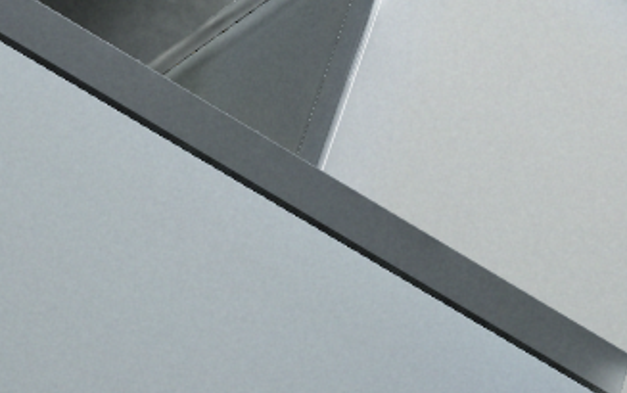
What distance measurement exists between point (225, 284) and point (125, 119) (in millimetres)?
58

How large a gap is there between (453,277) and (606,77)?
0.764 metres

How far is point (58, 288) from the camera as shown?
155.4cm

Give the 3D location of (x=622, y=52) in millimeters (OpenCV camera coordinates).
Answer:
(141, -66, 2392)

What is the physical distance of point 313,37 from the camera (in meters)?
2.379

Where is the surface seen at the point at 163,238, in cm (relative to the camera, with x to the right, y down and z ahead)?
(-4.5, 1.3, 157.9)

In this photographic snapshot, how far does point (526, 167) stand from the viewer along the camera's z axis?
234.2 centimetres

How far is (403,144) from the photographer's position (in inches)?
91.02

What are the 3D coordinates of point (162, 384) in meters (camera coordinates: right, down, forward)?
(-0.045, 0.056, 1.561)

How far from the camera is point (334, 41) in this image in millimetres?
2351

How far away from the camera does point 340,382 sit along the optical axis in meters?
1.594

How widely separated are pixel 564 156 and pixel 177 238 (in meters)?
0.790

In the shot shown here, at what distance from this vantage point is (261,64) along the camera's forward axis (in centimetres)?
242.4

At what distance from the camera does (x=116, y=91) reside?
158.7 centimetres

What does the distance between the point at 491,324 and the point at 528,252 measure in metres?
0.699

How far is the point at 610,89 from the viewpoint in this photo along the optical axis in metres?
2.381
